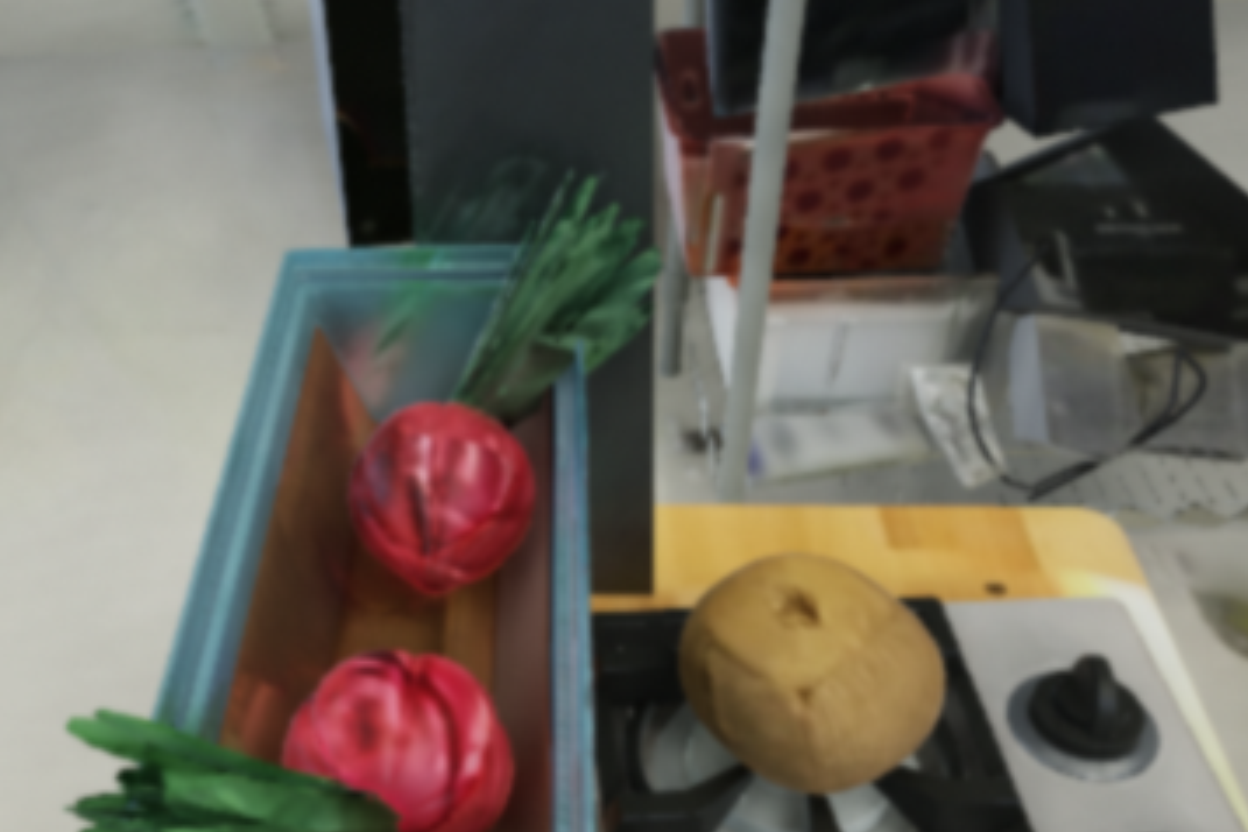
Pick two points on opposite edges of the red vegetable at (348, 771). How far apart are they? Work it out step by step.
True size ≈ 9.9 cm
Edges: (77, 817), (510, 744)
Apparent size = √((510 − 77)² + (817 − 744)²) = 439 px
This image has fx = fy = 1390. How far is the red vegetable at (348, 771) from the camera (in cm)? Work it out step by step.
Depth = focal length × true size ÷ apparent size = 1390 × 9.9 ÷ 439 = 31.3 cm
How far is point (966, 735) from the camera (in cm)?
48.7
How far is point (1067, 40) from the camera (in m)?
1.10
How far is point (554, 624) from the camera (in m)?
0.34
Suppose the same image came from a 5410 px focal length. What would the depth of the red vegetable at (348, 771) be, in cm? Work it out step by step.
Depth = focal length × true size ÷ apparent size = 5410 × 9.9 ÷ 439 = 122.0 cm
